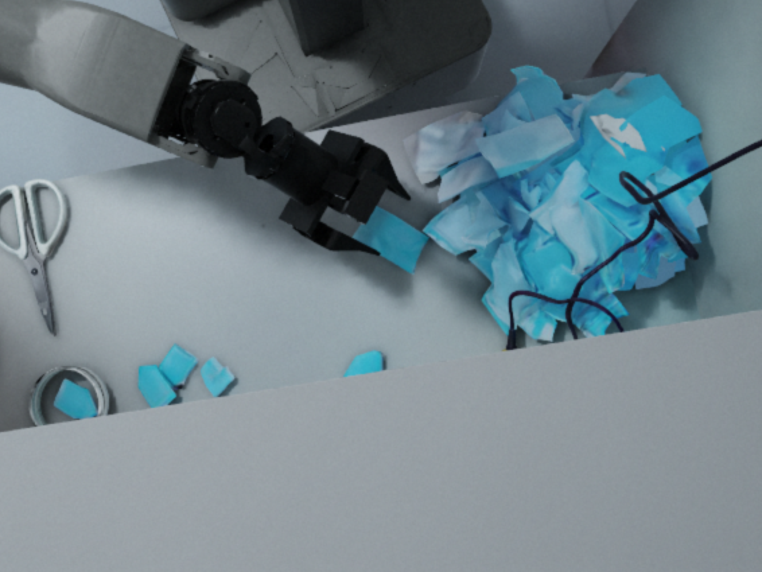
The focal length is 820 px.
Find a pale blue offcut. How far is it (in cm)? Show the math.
Pixel: (457, 132)
Edges: (410, 164), (483, 122)
Size in pixels = √((483 - 410)² + (164 - 122)²) = 84 px
Physical size ≈ 8.7 cm
Depth = focal length × physical size / size in pixels = 820 × 8.7 / 84 = 84.9 cm
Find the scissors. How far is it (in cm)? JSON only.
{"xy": [37, 260], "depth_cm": 92.2}
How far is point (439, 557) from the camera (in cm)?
50.8
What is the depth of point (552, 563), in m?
0.501
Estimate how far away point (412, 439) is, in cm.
51.7
